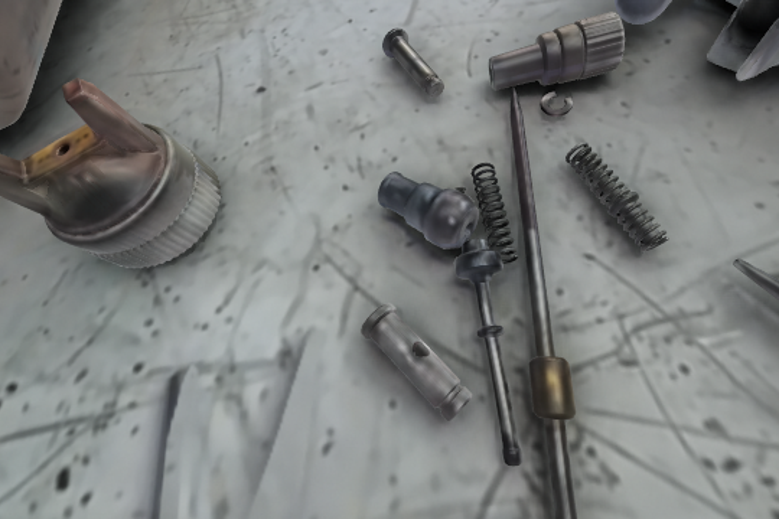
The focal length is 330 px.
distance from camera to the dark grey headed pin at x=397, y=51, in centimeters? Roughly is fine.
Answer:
Close to 10 centimeters.
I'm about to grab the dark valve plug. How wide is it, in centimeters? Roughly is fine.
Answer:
Best guess: 1 centimeter.
